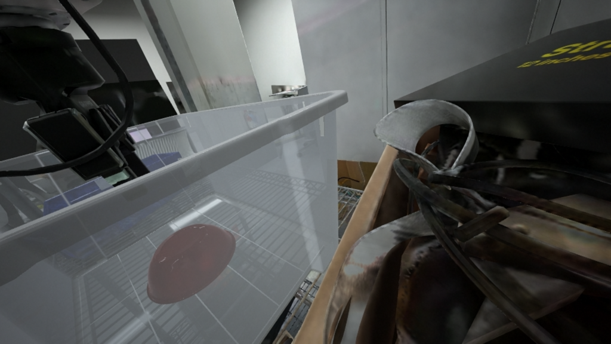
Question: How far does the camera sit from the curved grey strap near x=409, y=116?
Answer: Roughly 11.7 centimeters

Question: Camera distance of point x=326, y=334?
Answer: Roughly 6.4 centimeters

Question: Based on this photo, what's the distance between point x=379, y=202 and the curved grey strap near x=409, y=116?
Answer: Roughly 5.6 centimeters

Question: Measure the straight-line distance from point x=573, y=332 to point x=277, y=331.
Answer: Roughly 88.9 centimeters

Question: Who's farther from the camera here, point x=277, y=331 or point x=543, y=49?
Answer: Point x=277, y=331

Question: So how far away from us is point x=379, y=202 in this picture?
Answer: Roughly 12.0 centimeters

